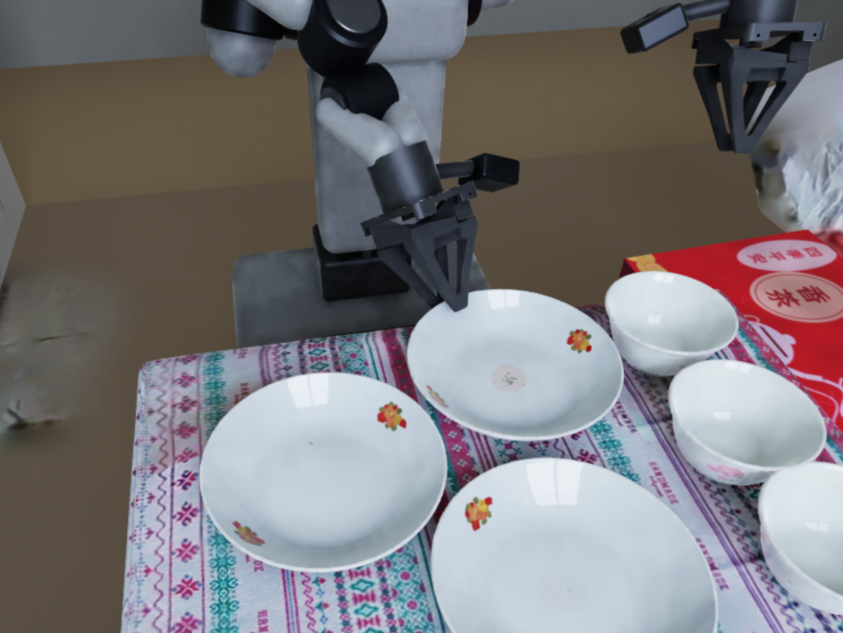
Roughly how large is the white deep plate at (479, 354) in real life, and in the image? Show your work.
Real span ≈ 17.7 cm
Edges: (407, 347), (622, 383)
Apparent span = sqrt((622 - 407)^2 + (383 - 347)^2) = 218 px
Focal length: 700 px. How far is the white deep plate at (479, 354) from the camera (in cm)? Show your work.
Depth = focal length * real span / apparent span = 700 * 17.7 / 218 = 56.8 cm
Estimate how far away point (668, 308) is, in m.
0.639
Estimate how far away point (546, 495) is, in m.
0.509
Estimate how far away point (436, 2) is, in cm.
78.0
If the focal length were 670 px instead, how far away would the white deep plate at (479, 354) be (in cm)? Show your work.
Depth = focal length * real span / apparent span = 670 * 17.7 / 218 = 54.4 cm
